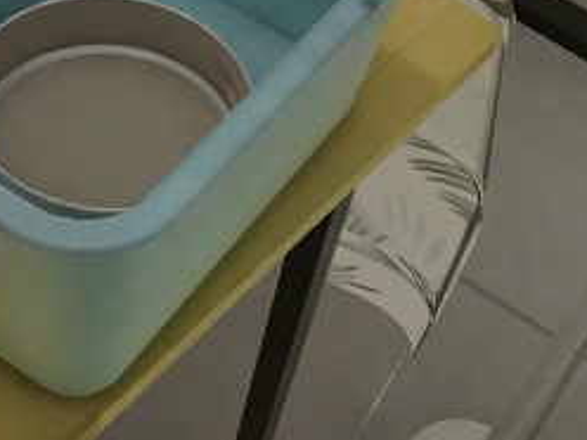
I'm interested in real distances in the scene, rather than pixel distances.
<question>how far is it pixel (20, 95) to pixel (323, 242)</question>
<answer>Around 1.1 ft</answer>
<question>What depth would a depth sensor at the camera report for pixel (323, 242)?</question>
<answer>Around 2.9 ft</answer>
<question>Work out which of pixel (377, 434) and pixel (81, 365) is closer to the camera.</question>
<answer>Pixel (81, 365)</answer>
<question>I'd like the distance from the camera to pixel (20, 95).</question>
<answer>Around 2.1 ft</answer>
<question>How far away from the viewer does pixel (500, 138) sit?</question>
<answer>Around 5.7 ft</answer>
<question>Find the real distance, not the image one, between pixel (377, 434) and pixel (500, 138).</question>
<answer>Around 1.8 ft</answer>
<question>How far away does pixel (422, 415) sit from the point where this was shot?</question>
<answer>Around 4.7 ft</answer>
